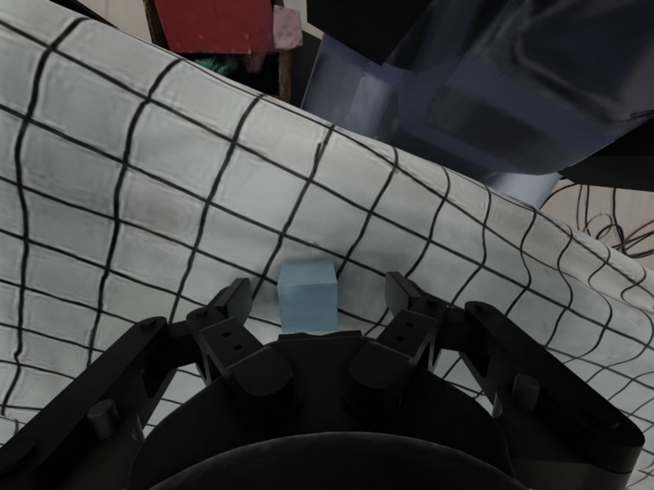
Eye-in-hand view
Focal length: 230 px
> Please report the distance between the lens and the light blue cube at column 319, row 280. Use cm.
around 13.6 cm
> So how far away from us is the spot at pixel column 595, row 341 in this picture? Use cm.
around 20.4 cm
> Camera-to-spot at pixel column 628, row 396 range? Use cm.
around 24.7 cm
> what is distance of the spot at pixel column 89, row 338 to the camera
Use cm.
around 17.7 cm
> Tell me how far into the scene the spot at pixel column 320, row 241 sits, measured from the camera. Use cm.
around 15.6 cm
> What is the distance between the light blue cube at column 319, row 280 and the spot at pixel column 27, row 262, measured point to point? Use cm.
around 19.3 cm
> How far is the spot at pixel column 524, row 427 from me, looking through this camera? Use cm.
around 5.7 cm
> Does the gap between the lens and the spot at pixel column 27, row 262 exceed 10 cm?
yes
